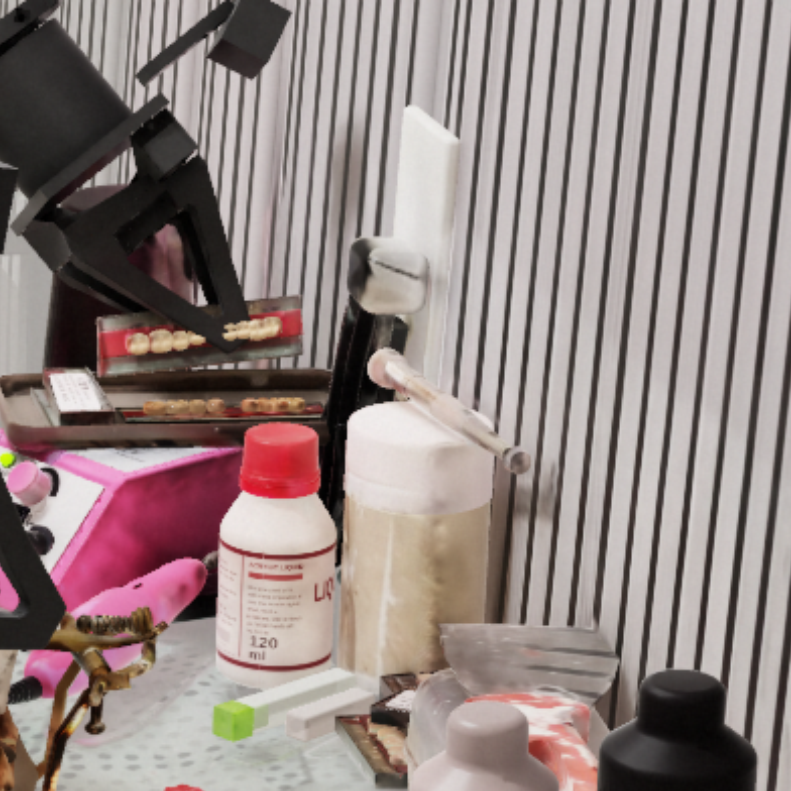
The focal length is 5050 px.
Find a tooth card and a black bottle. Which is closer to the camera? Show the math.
Tooth card: pixel (146, 331), depth ~ 210.0 cm
Black bottle: pixel (683, 773), depth ~ 148.2 cm
Compare the depths: 148.2 < 210.0
Closer to the camera: black bottle
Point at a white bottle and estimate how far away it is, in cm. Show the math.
Location: (277, 636)
Edge pixels: (217, 589), (334, 592)
Apparent size = sqrt((334 - 217)**2 + (592 - 589)**2) = 117 px
True size ~ 4.5 cm
Depth = focal length * true size / apparent size = 5050 * 4.5 / 117 = 194.2 cm
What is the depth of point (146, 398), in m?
2.130
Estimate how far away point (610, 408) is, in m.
1.840
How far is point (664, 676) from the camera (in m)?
1.499
